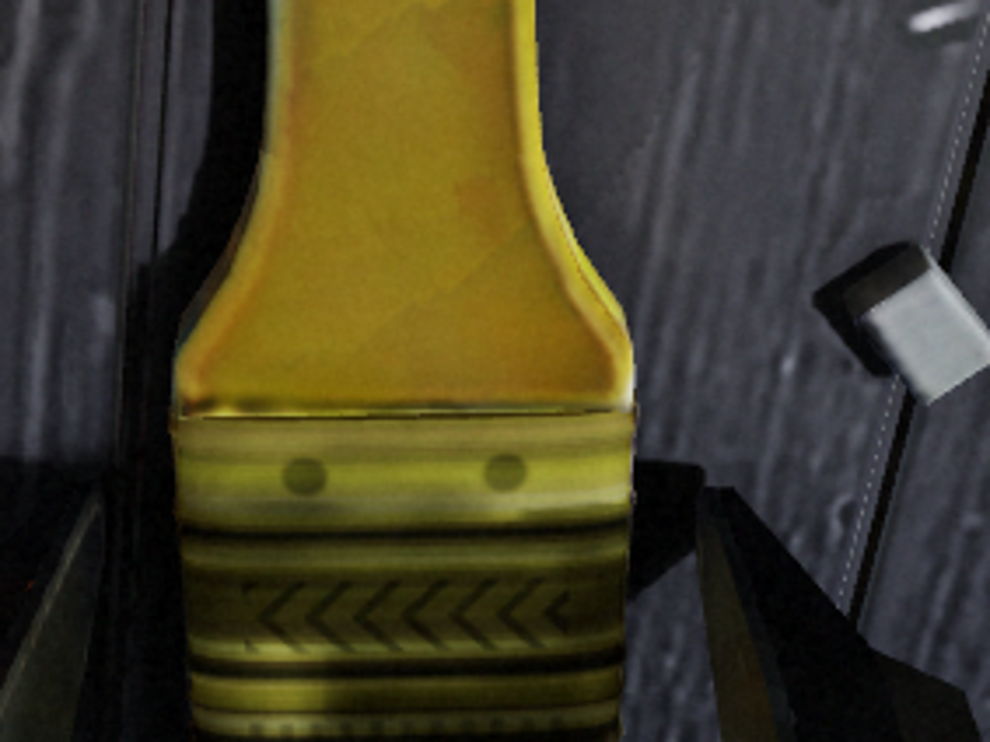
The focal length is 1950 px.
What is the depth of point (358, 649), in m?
0.152
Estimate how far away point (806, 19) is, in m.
0.142
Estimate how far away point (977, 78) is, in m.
0.145
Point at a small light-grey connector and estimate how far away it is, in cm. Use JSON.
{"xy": [918, 302], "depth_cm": 14.5}
